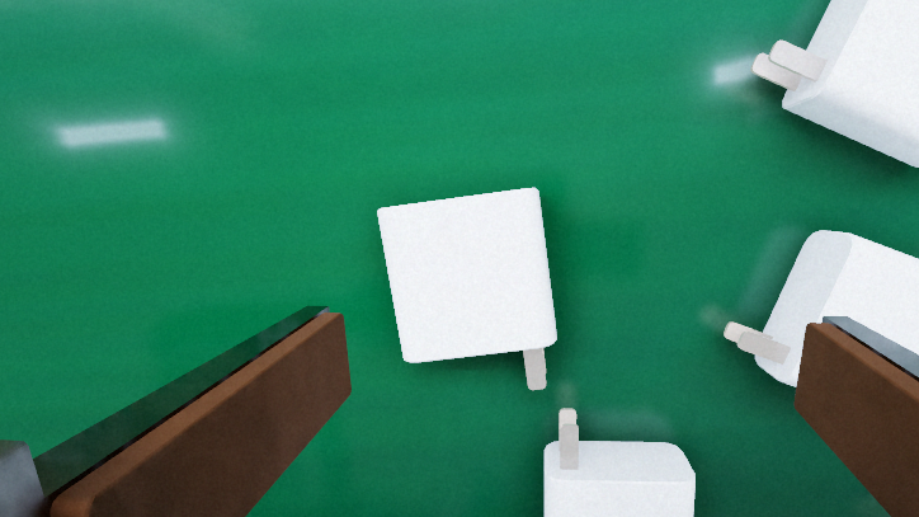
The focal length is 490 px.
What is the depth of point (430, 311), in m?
0.153
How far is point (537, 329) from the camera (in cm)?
15.3
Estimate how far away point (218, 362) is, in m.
0.061
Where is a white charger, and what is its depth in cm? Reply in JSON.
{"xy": [457, 262], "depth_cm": 15.0}
